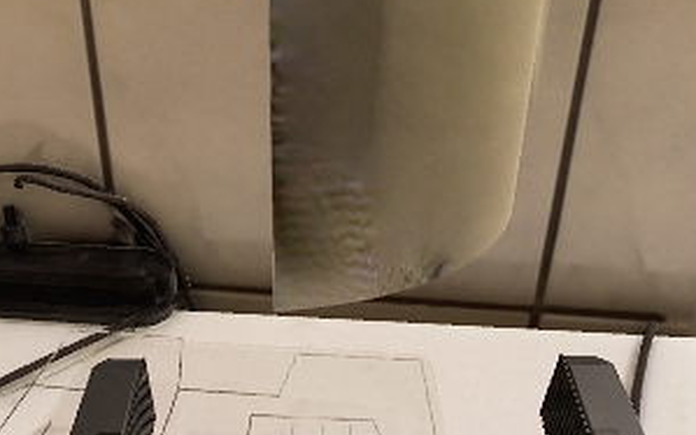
How far back from the lens is the spot at pixel (492, 133)? Report lengths in centimeters.
Answer: ~16.9 cm
How far back from the lens is the spot at pixel (436, 17)? Report lengths in centimeters.
Answer: ~14.2 cm
How far back from the lens is the black power strip seen at (26, 271)? Report lengths in centimeters.
Answer: ~50.7 cm
How far back from the lens is the spot at pixel (66, 280)? Report lengths in centimeters.
Answer: ~50.2 cm
How far back from the lens is the spot at pixel (105, 426)? Report lengths in centimeters.
Answer: ~11.2 cm
How far back from the lens is the spot at pixel (494, 59)? Report lengths in centimeters.
Answer: ~15.9 cm
